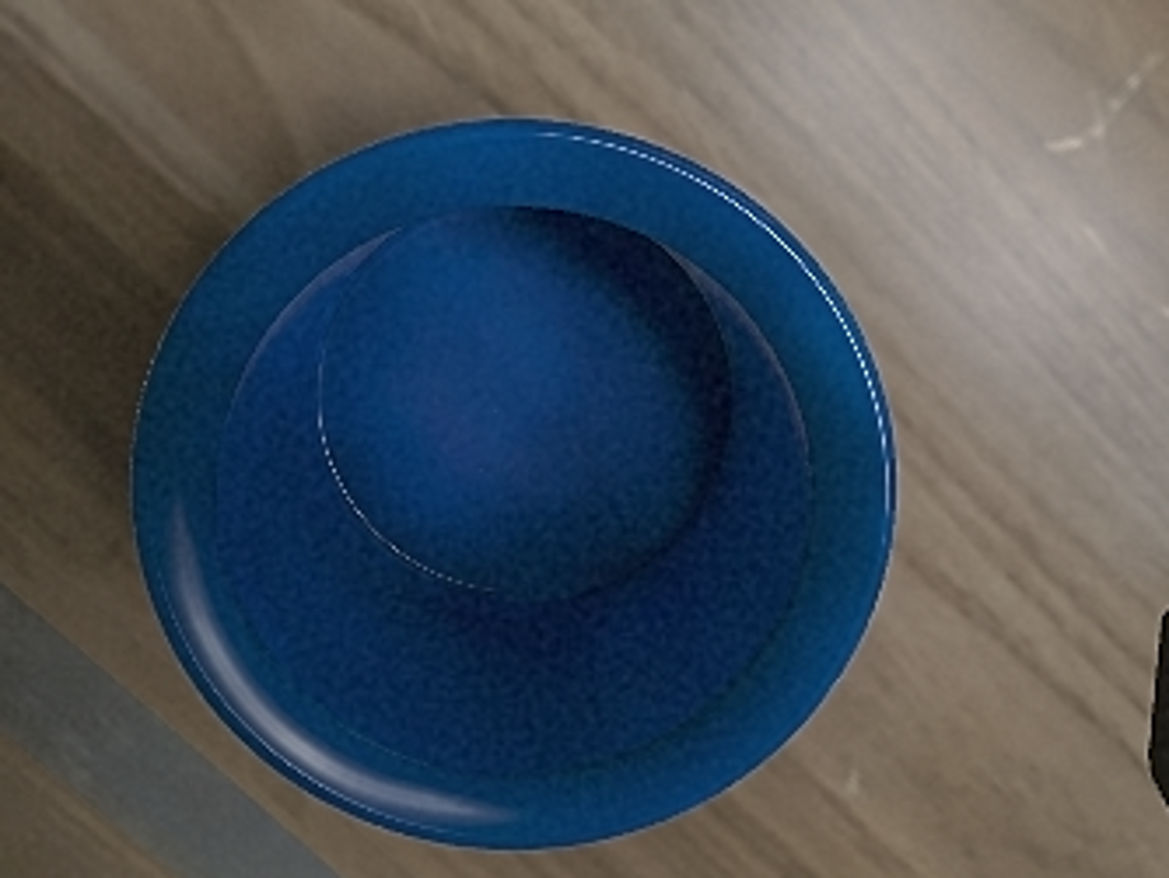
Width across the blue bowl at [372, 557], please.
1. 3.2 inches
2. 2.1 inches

1

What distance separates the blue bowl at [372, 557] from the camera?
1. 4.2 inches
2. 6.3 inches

2

